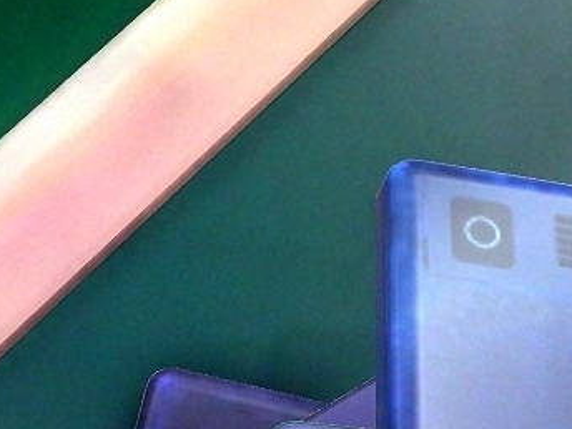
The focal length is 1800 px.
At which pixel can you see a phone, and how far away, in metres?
[546,359], 0.353 metres

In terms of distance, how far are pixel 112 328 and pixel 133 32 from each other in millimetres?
76

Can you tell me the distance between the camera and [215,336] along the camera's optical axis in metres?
0.418

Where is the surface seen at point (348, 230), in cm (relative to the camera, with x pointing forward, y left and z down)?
(43.1, -1.5, 0.4)

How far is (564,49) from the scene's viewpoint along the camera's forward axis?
17.96 inches

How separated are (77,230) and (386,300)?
0.308ft

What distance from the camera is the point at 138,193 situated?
1.393 feet

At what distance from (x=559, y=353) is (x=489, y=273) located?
2.1cm

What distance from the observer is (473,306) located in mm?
356

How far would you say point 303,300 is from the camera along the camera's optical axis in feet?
1.389

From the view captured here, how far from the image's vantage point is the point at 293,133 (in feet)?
1.445

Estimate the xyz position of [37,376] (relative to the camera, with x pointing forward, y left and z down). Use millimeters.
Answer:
(410, 57, 37)

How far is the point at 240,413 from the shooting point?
15.62 inches

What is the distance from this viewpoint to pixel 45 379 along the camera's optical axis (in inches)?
16.15

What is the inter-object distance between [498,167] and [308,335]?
0.065 metres
